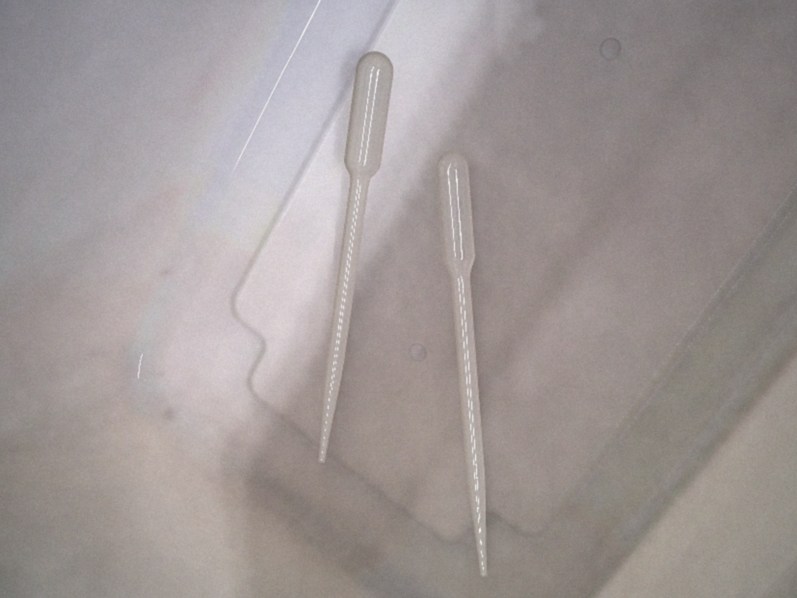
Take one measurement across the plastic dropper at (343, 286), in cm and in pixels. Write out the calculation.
Physical size ≈ 13.8 cm
Opposite edges: (319, 461), (377, 51)
Size in the image = √((377 − 319)² + (461 − 51)²) = 414 px
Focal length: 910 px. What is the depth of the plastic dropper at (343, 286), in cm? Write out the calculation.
Depth = focal length × physical size ÷ size in the image = 910 × 13.8 ÷ 414 = 30.3 cm
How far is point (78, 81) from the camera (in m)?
0.241
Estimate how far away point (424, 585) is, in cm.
32.4
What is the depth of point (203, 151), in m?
0.303
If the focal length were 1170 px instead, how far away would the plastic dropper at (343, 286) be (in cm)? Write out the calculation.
Depth = focal length × physical size ÷ size in the image = 1170 × 13.8 ÷ 414 = 39.0 cm
